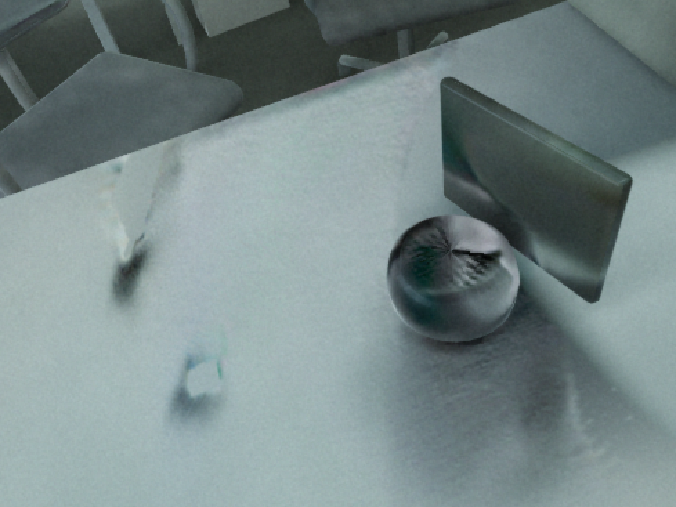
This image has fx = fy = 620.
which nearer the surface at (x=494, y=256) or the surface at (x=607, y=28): The surface at (x=494, y=256).
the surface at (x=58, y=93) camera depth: 141 centimetres.
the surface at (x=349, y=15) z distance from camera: 143 centimetres.
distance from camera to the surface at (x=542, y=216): 50 centimetres.
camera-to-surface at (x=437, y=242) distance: 53 centimetres.
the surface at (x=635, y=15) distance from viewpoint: 72 centimetres.
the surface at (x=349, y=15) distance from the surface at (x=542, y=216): 108 centimetres.
